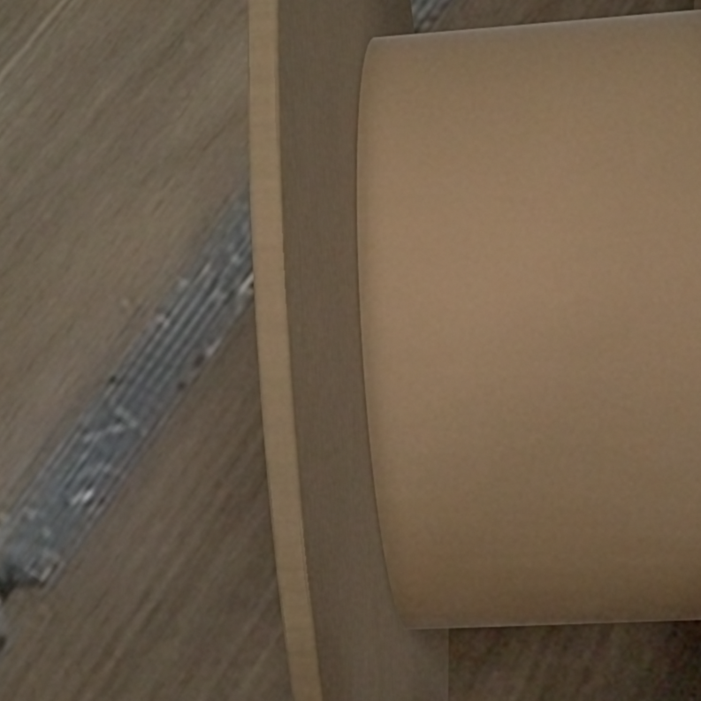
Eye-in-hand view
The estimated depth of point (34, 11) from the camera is 39.3 cm.
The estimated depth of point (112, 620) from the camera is 30.9 cm.
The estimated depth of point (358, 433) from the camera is 16.2 cm.
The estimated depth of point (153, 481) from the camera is 32.3 cm.
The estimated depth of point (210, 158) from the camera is 36.2 cm.
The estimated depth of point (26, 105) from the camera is 37.9 cm.
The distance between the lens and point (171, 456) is 32.5 cm.
